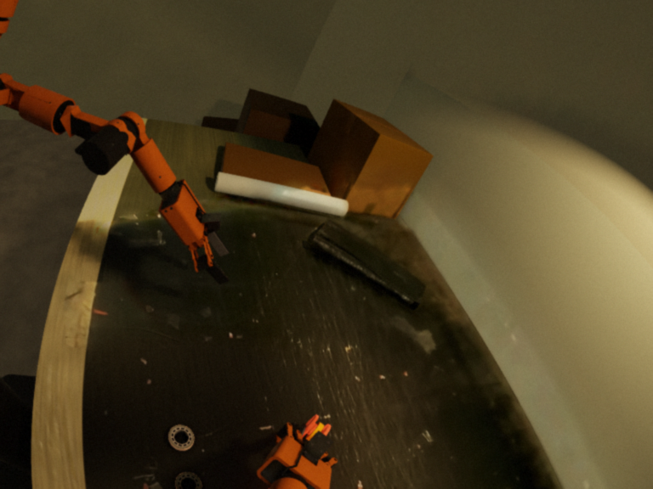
Which one's nearer, the surface at (339, 193) or the tape roll seen at (184, 447)?
The tape roll seen at (184, 447).
Tell me which of the cardboard box seen at (377, 154) and the surface at (56, 465) is more distant from the lens.
The cardboard box seen at (377, 154).
How much distance separates the camera from the long white cylinder seen at (321, 202) in inches? Roughly is fine.
Around 44 inches.
What's the depth to the surface at (129, 329) in inches? Roughly is fine.
Around 20 inches.
Compute the norm of the vector from the long white cylinder seen at (321, 202) to the tape roll seen at (184, 447). (Unit: inches) Roughly is fine.
Around 35 inches.
Give me the direct distance from the cardboard box seen at (377, 154) to the surface at (129, 329). (Unit: inches) Roughly is fine.
Around 38 inches.
